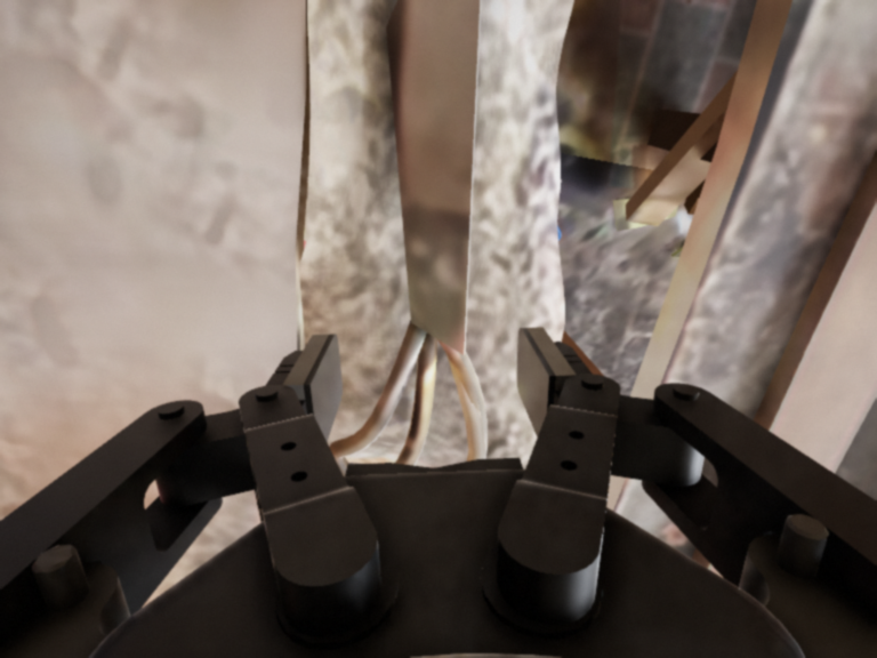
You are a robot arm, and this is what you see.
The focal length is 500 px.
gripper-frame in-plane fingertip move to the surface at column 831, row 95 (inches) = right: 6 / up: 3
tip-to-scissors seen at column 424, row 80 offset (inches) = left: 0 / up: 3 / forward: 2
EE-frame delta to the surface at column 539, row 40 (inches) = right: 2 / up: 4 / forward: 3
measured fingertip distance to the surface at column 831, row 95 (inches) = 7
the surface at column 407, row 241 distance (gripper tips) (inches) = 2
